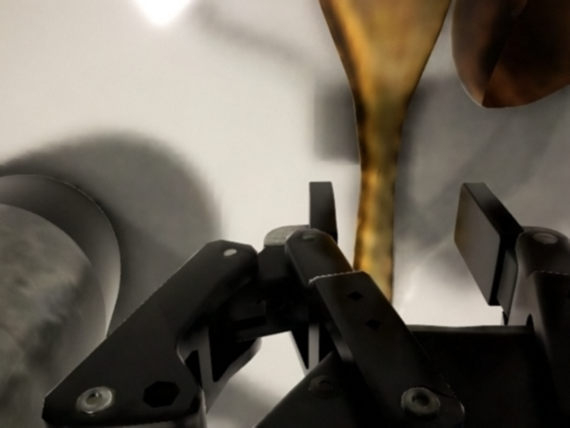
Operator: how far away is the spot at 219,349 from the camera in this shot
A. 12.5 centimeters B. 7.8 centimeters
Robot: A
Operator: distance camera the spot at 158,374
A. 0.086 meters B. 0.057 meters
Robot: A
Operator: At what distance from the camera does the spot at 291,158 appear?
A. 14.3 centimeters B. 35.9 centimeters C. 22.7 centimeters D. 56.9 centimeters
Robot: C
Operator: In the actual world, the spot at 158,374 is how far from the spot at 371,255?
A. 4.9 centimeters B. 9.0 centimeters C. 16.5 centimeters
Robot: C
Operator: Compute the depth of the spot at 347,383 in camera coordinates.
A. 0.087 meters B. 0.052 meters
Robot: A
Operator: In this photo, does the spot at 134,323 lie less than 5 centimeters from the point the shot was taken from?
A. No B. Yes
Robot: A
